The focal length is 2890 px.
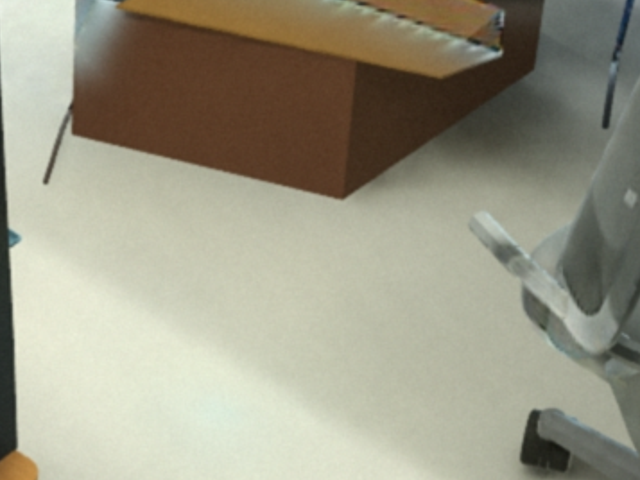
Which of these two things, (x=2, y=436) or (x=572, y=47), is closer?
(x=2, y=436)

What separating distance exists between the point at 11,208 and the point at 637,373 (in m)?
1.108

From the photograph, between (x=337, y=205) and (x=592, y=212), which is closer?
(x=592, y=212)

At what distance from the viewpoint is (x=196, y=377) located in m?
3.119

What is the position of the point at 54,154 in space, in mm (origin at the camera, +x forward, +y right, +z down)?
(3407, -313, -100)

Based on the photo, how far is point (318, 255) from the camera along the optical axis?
130.09 inches

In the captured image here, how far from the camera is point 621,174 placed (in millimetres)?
2367

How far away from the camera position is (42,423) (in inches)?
119.74

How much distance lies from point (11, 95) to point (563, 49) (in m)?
0.709

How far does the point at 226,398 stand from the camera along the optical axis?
3.095 m

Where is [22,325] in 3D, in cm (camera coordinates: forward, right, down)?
(316.7, -32.6, 9.3)

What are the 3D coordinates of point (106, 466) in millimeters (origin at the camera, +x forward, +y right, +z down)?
(2996, -221, 235)

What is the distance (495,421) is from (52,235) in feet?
1.863

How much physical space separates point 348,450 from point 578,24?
0.899 meters

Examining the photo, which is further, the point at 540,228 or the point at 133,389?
the point at 540,228

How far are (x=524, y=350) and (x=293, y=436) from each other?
0.997 ft

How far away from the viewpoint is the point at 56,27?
11.913 ft

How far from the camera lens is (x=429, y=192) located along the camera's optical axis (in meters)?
3.415

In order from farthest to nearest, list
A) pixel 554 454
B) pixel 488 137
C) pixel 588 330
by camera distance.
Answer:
1. pixel 488 137
2. pixel 554 454
3. pixel 588 330

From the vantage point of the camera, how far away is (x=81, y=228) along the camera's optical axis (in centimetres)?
331.1

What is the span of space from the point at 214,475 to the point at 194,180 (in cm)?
51.3

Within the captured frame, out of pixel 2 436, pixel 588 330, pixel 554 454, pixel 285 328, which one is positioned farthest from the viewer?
pixel 285 328

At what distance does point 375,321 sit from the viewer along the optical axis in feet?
10.556
